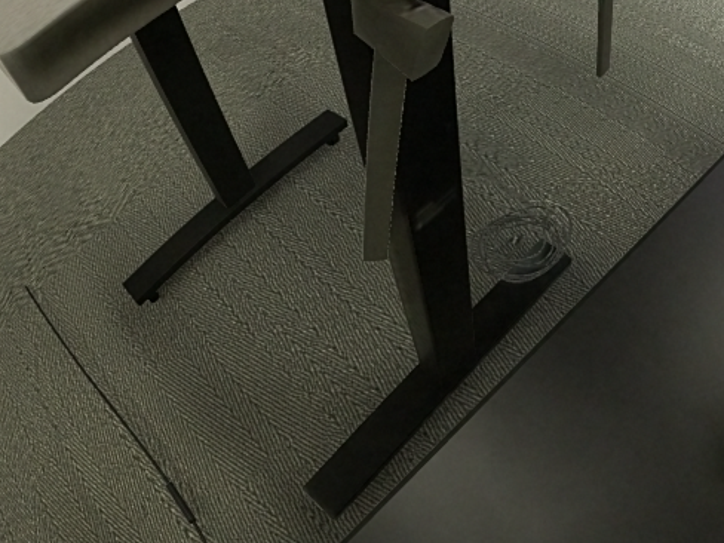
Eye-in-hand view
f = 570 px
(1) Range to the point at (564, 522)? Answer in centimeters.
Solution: Estimated at 16.3 cm.
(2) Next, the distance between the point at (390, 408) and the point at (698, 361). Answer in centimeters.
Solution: roughly 73.8 cm
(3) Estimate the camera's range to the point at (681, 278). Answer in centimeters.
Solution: Approximately 20.3 cm.
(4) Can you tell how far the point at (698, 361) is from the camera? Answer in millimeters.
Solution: 183 mm.
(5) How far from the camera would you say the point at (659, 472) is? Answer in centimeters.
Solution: The point at (659, 472) sits about 16.4 cm away.
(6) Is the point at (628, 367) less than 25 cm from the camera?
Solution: yes
